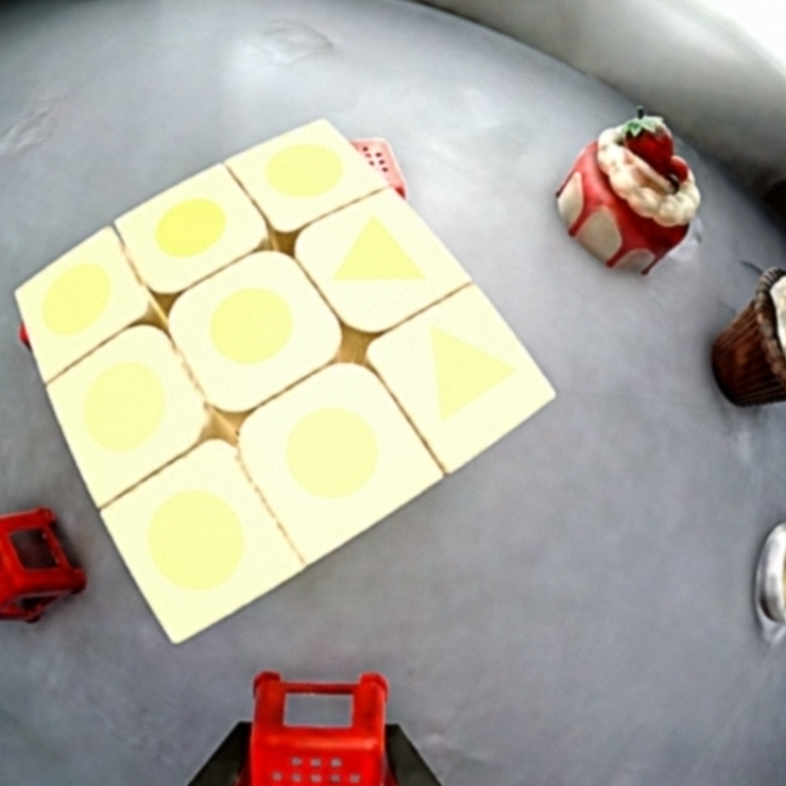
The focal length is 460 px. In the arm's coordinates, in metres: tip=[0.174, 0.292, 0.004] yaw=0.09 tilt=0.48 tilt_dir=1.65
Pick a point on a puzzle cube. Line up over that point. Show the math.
Puzzle cube: at (266, 400)
Spot straight below the gripper: (316, 674)
Gap right in the image ~ -0.007 m
Gap up in the image ~ 0.079 m
Image right, in the arm's axes = (cos(yaw), sin(yaw)) = (cos(0.09), sin(0.09)) = (0.996, 0.090)
Image up, in the arm's axes = (-sin(yaw), cos(yaw)) = (-0.090, 0.996)
Move = gap right * image right + gap up * image up = -0.007 * (0.996, 0.090) + 0.079 * (-0.090, 0.996) = (-0.014, 0.078) m
Goal = tip + move = (0.174, 0.292) + (-0.014, 0.078) = (0.160, 0.370) m
Distance to move = sqrt((-0.014)**2 + 0.078**2) = 0.079 m
Lined up before moving (within 0.02 m)? 0.079 >= 0.02, so no
